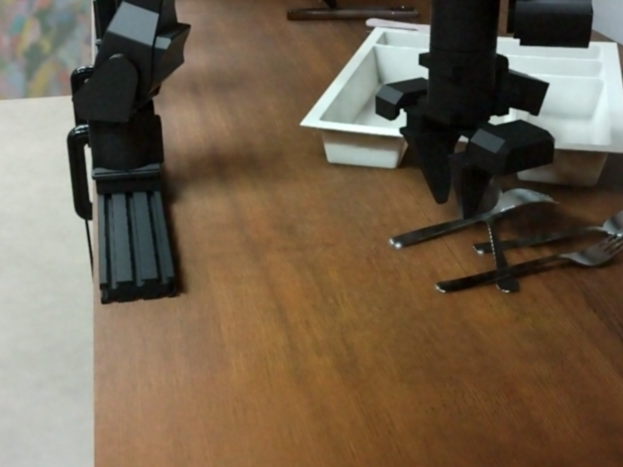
From where the picture was taken, the spot at (271, 228) is about 89.3 centimetres away.
From the viewpoint of this photo, the spot at (350, 113) is 114.1 centimetres away.
The spot at (111, 38) is at a depth of 84.2 centimetres.
distance from the spot at (281, 132) to the spot at (9, 314) is roughly 128.5 centimetres
